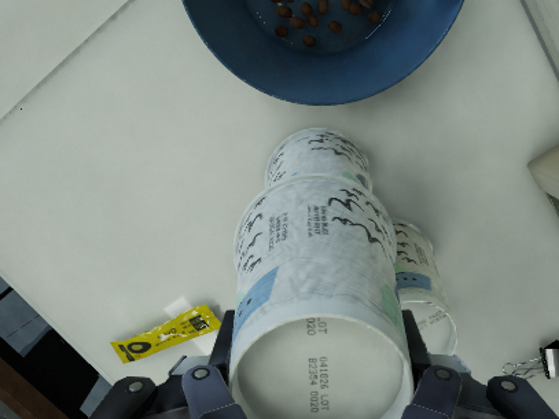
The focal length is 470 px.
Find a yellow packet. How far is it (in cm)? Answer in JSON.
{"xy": [186, 327], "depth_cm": 42.4}
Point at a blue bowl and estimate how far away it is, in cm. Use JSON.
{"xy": [241, 3], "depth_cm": 32.9}
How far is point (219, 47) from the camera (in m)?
0.291
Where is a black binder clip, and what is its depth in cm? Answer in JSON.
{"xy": [555, 355], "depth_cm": 42.7}
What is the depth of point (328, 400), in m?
0.164
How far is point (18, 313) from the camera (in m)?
1.416
